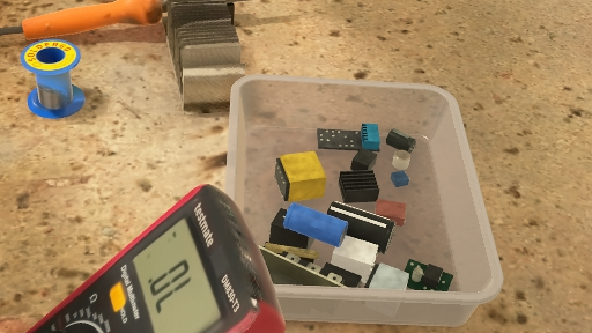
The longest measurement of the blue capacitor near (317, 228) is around 4.0 cm.
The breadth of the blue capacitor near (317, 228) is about 1.7 cm.
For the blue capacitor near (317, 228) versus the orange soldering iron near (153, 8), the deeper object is the orange soldering iron.
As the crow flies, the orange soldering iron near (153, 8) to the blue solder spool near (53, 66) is 11.7 cm.
